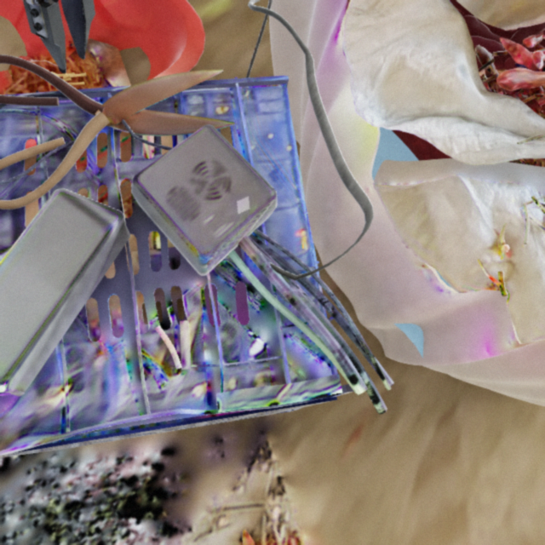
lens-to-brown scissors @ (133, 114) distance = 0.455 metres.
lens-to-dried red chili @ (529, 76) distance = 0.587 metres.
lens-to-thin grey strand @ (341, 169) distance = 0.442 metres.
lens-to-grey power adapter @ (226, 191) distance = 0.405 metres.
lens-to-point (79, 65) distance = 0.958 metres.
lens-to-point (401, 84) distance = 0.530 metres.
